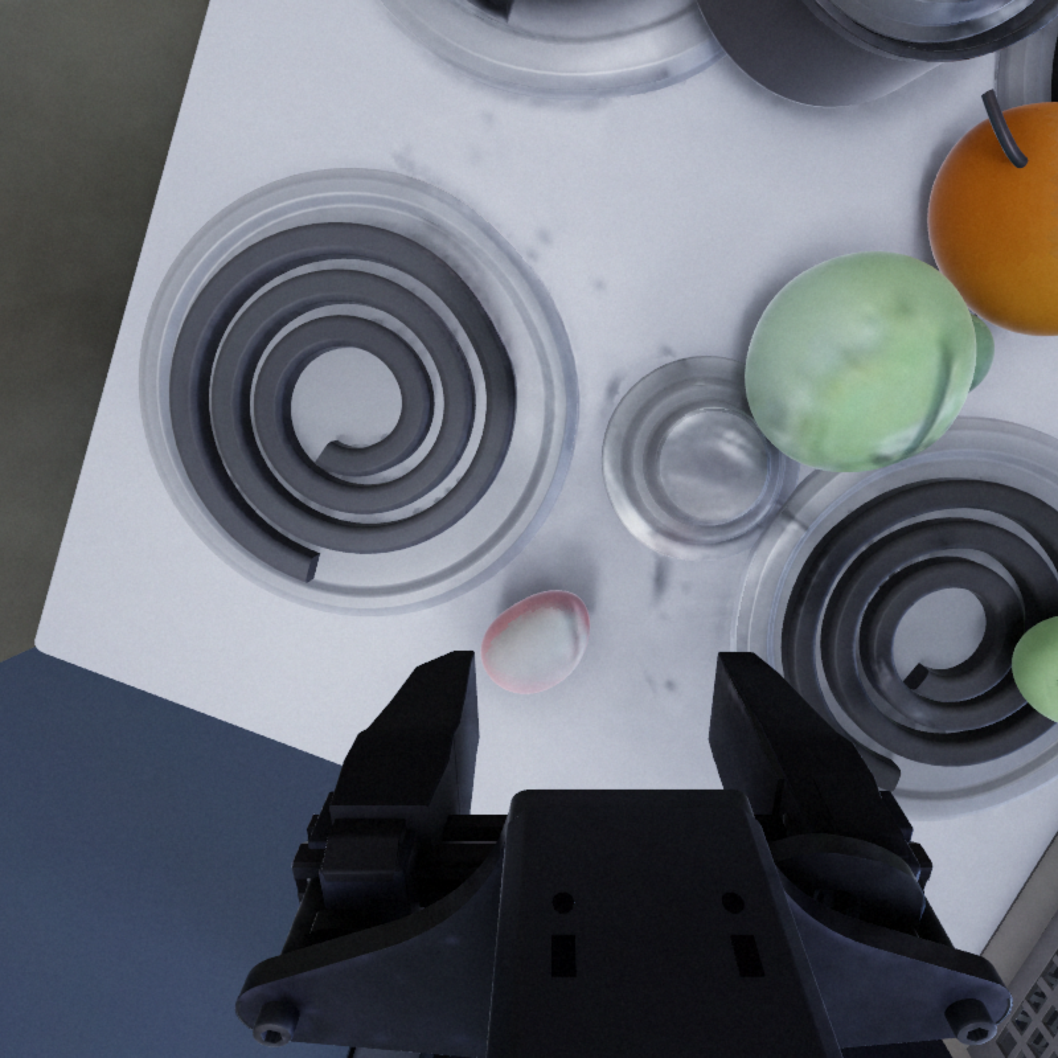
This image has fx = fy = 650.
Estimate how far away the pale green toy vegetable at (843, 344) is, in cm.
15.3
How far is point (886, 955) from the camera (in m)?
0.081
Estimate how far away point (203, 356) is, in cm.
18.4
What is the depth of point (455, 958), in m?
0.082
